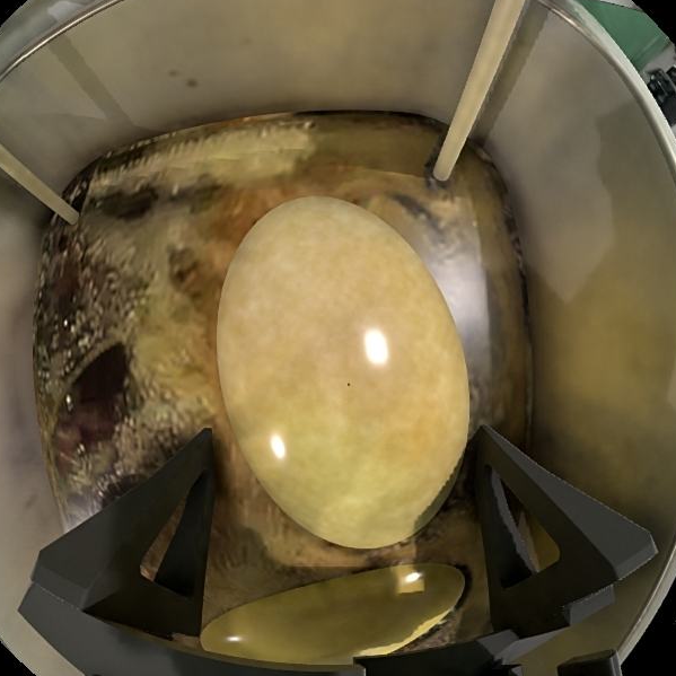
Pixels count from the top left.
In this image, the depth of the spot at [529, 129] is roughly 8 cm.
From the lens, the spot at [292, 176] is about 11 cm away.
Along the camera's viewing axis, the spot at [339, 465] is 9 cm out.
The camera depth at the spot at [393, 159] is 11 cm.
